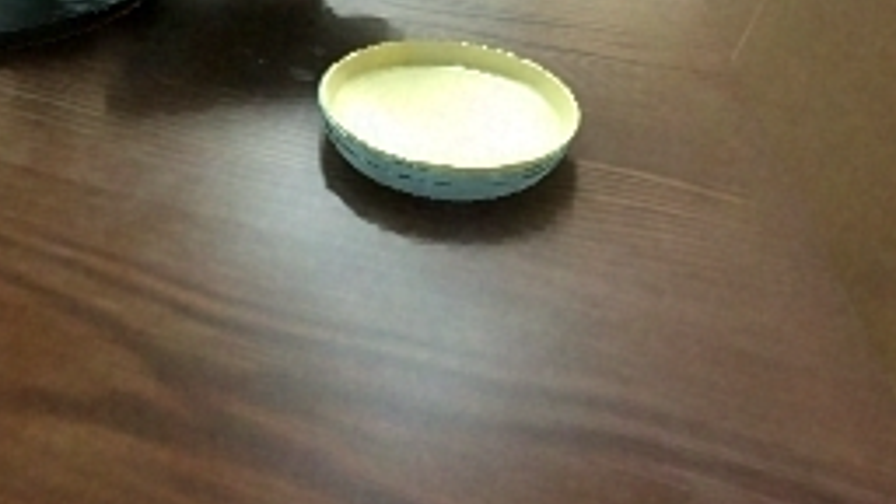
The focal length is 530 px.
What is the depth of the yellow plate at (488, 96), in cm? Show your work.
True size ≈ 18.4 cm
Edges: (326, 108), (577, 108)
Size in pixels = 577 − 326 = 251 px
Depth = focal length × true size ÷ size in pixels = 530 × 18.4 ÷ 251 = 38.9 cm
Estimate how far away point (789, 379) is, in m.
0.263
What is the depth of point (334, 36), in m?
0.531
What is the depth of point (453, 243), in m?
0.322
